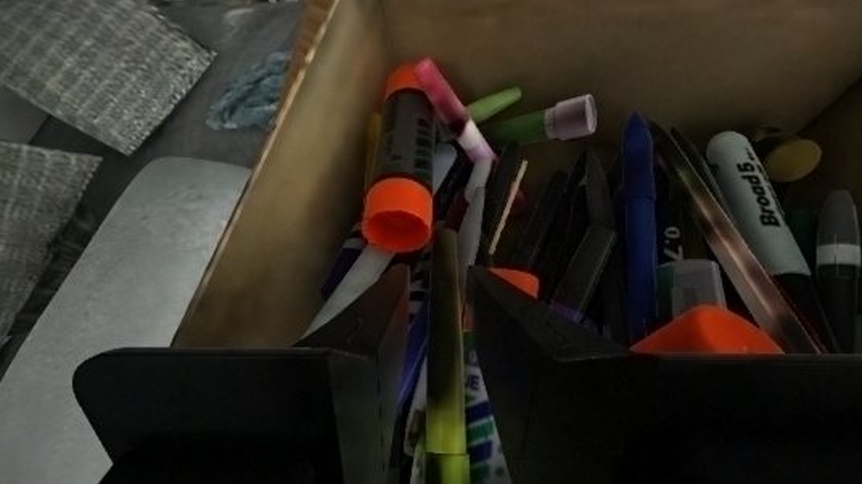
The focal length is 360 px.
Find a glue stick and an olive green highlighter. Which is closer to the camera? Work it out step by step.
Glue stick: pixel (389, 227), depth ≈ 15.0 cm
Olive green highlighter: pixel (449, 357), depth ≈ 12.1 cm
Depths: 12.1 < 15.0
Answer: olive green highlighter
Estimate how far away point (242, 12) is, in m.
1.243
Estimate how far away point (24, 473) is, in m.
0.445
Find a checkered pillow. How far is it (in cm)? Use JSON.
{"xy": [68, 29], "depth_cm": 93.7}
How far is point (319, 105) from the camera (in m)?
0.138
